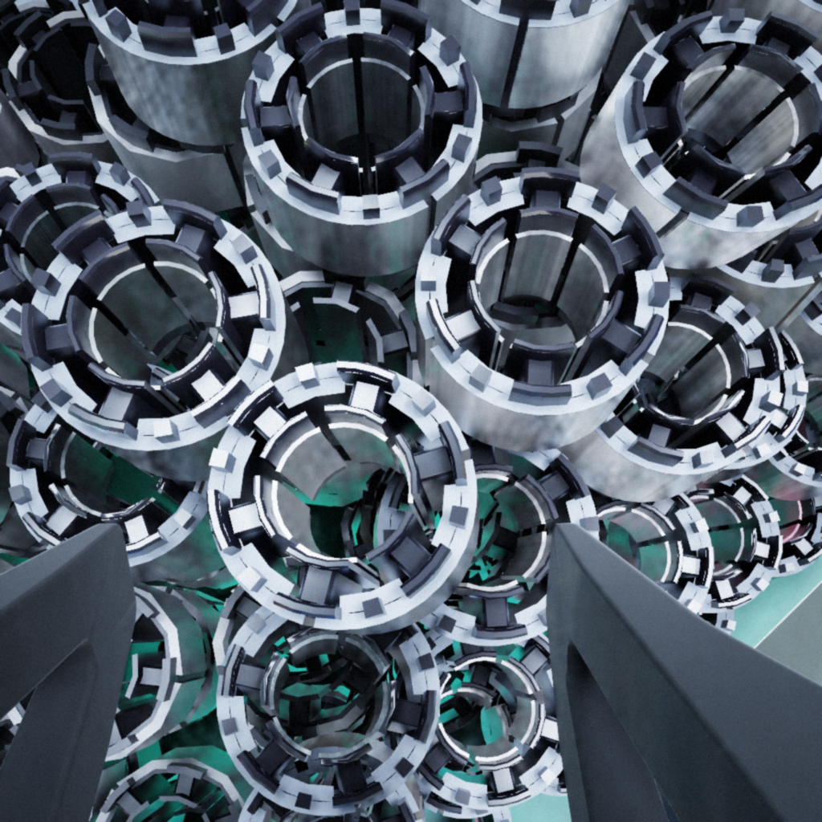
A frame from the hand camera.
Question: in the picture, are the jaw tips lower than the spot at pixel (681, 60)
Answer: Yes.

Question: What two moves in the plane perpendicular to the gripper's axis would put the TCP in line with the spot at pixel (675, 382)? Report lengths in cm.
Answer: The gripper should go 6.5 cm right and 1.7 cm down.

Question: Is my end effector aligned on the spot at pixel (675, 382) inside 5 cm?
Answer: no

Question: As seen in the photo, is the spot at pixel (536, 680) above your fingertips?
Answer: No.

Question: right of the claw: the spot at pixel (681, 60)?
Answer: yes

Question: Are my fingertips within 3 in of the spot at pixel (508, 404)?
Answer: yes

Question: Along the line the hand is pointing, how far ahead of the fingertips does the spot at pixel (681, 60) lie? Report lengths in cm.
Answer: The spot at pixel (681, 60) is 6.1 cm ahead.

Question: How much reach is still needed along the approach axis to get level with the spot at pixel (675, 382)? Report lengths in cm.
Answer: Something like 8.2 cm.

